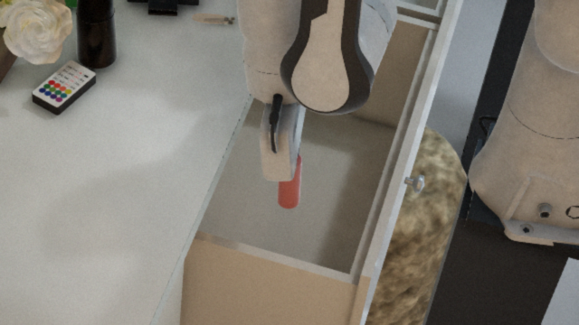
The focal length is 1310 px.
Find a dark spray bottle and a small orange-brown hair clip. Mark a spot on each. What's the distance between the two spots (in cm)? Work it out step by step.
Dark spray bottle: pixel (90, 41), depth ≈ 165.0 cm
Small orange-brown hair clip: pixel (199, 16), depth ≈ 176.8 cm
Gap in the image plane ≈ 13.6 cm
Depth gap = 176.8 - 165.0 = 11.8 cm
Distance = √(gap in the image plane² + depth gap²) = √(13.6² + 11.8²) = 18.0 cm
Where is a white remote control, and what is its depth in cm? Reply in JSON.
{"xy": [77, 83], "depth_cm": 164.5}
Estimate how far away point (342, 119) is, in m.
2.075
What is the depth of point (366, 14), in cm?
142.0
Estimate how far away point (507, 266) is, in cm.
162.1
